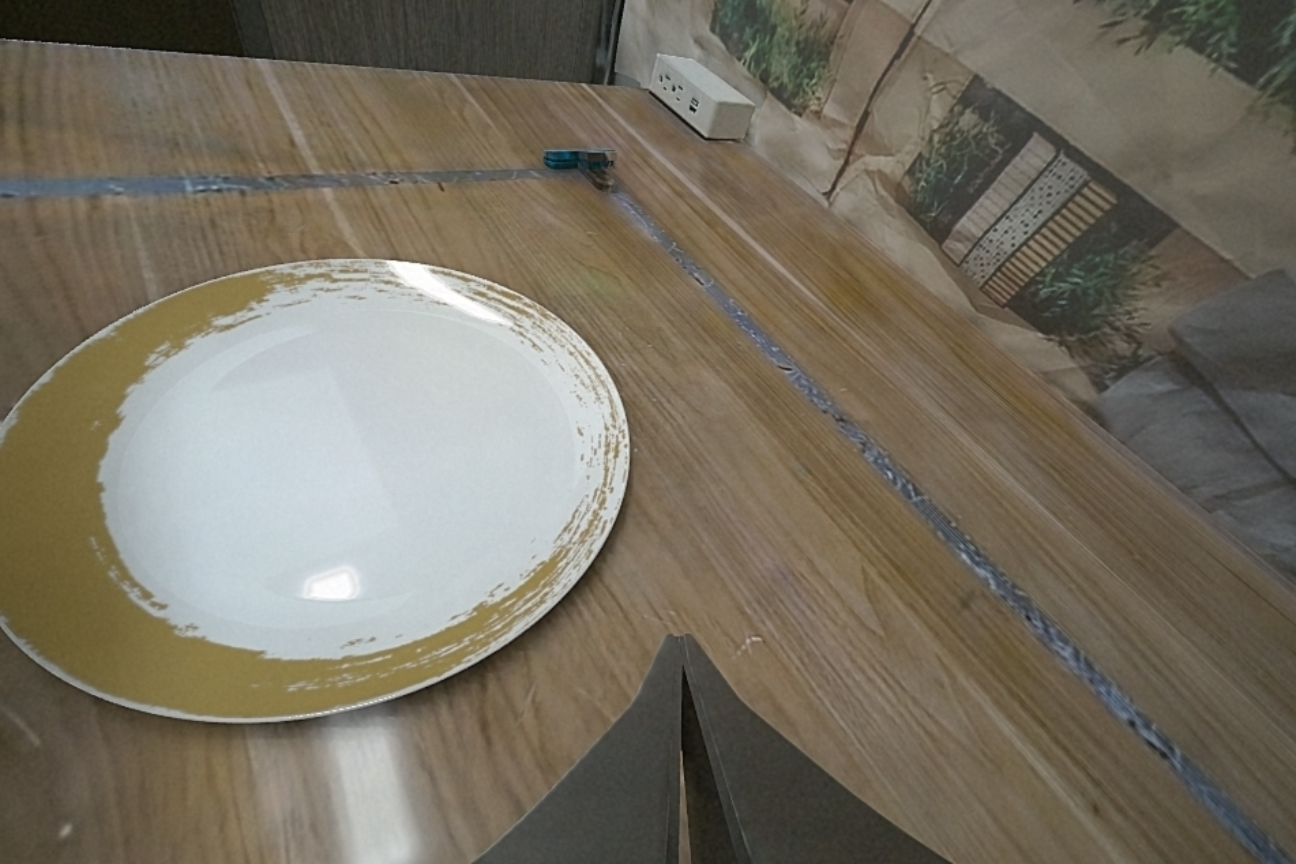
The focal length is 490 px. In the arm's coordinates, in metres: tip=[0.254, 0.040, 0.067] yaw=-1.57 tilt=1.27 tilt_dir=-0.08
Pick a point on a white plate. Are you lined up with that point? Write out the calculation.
White plate: pixel (438, 457)
Going straight down, the gripper lands at: (588, 733)
Error right in the picture ≈ -0.092 m
Error up in the picture ≈ 0.121 m
Picture right, in the arm's axes = (cos(yaw), sin(yaw)) = (cos(-1.57), sin(-1.57)) = (0.001, -1.000)
Picture up, in the arm's axes = (-sin(yaw), cos(yaw)) = (1.000, 0.001)
Move = error right · picture right + error up · picture up = -0.092 · (0.001, -1.000) + 0.121 · (1.000, 0.001) = (0.121, 0.092) m
Goal = tip + move = (0.254, 0.040) + (0.121, 0.092) = (0.375, 0.132) m
Distance to move = √(0.121² + 0.092²) = 0.152 m
Lined up (within 0.02 m)? 0.152 ≥ 0.02, so no
